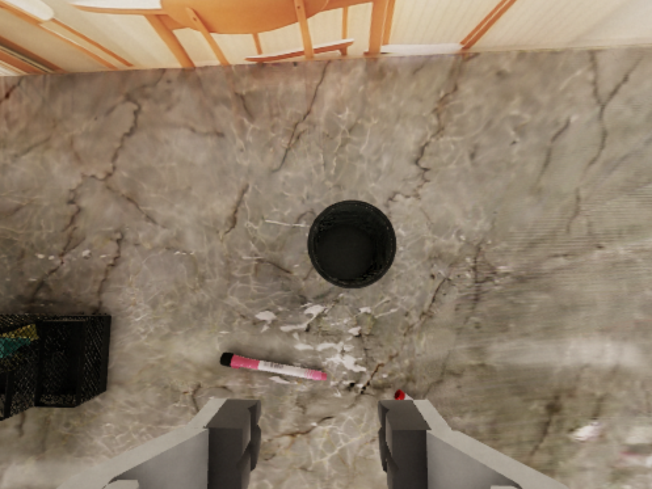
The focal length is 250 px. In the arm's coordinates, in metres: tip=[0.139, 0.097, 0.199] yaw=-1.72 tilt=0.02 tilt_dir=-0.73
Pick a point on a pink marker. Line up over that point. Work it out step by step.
Pink marker: pixel (289, 371)
Going straight down, the gripper lands at: (324, 307)
Offset right in the image ≈ -0.047 m
Offset up in the image ≈ -0.080 m
Image right, in the arm's axes = (cos(yaw), sin(yaw)) = (cos(-1.72), sin(-1.72)) = (-0.149, -0.989)
Image up, in the arm's axes = (-sin(yaw), cos(yaw)) = (0.989, -0.149)
Move = offset right · image right + offset up · image up = -0.047 · (-0.149, -0.989) + (-0.080) · (0.989, -0.149) = (-0.072, 0.058) m
Target = tip + move = (0.139, 0.097) + (-0.072, 0.058) = (0.067, 0.155) m
Distance to move = √((-0.072)² + 0.058²) = 0.092 m
Lined up already (within 0.02 m)? 0.092 ≥ 0.02, so no
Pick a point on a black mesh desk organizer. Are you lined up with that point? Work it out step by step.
Black mesh desk organizer: pixel (71, 341)
Going straight down, the gripper lands at: (324, 307)
Offset right in the image ≈ -0.343 m
Offset up in the image ≈ -0.044 m
Image right, in the arm's axes = (cos(yaw), sin(yaw)) = (cos(-1.72), sin(-1.72)) = (-0.149, -0.989)
Image up, in the arm's axes = (-sin(yaw), cos(yaw)) = (0.989, -0.149)
Move = offset right · image right + offset up · image up = -0.343 · (-0.149, -0.989) + (-0.044) · (0.989, -0.149) = (0.008, 0.346) m
Target = tip + move = (0.139, 0.097) + (0.008, 0.346) = (0.147, 0.443) m
Distance to move = √(0.008² + 0.346²) = 0.346 m
Lined up (within 0.02 m)? 0.346 ≥ 0.02, so no
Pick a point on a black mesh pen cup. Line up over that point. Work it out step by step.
Black mesh pen cup: pixel (352, 240)
Going straight down, the gripper lands at: (324, 307)
Offset right in the image ≈ 0.038 m
Offset up in the image ≈ 0.091 m
Image right, in the arm's axes = (cos(yaw), sin(yaw)) = (cos(-1.72), sin(-1.72)) = (-0.149, -0.989)
Image up, in the arm's axes = (-sin(yaw), cos(yaw)) = (0.989, -0.149)
Move = offset right · image right + offset up · image up = 0.038 · (-0.149, -0.989) + 0.091 · (0.989, -0.149) = (0.084, -0.051) m
Target = tip + move = (0.139, 0.097) + (0.084, -0.051) = (0.223, 0.046) m
Distance to move = √(0.084² + (-0.051)²) = 0.098 m
Lined up already (within 0.02 m)? 0.098 ≥ 0.02, so no
